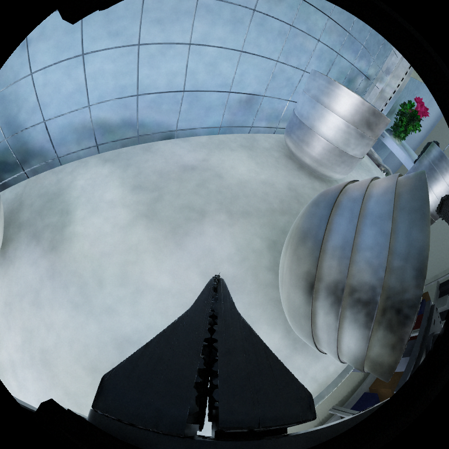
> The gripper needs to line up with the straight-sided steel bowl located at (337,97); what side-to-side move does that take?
right by 12.9 cm
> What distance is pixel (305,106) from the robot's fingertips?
23.9 cm
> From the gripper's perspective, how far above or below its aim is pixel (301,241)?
up by 2.5 cm
